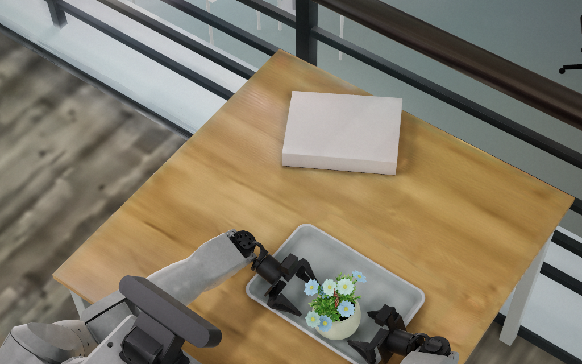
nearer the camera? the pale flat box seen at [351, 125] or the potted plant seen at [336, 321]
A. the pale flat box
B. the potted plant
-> B.
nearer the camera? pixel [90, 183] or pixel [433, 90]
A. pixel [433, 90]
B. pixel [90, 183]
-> A.
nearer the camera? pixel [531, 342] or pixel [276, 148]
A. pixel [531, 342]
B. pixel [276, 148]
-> B.
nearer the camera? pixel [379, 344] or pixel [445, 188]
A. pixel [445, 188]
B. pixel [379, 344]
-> B.
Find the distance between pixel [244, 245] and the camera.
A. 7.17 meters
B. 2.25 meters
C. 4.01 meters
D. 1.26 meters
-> B.
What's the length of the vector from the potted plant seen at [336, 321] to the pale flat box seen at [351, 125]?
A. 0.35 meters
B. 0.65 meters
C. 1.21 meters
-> B.
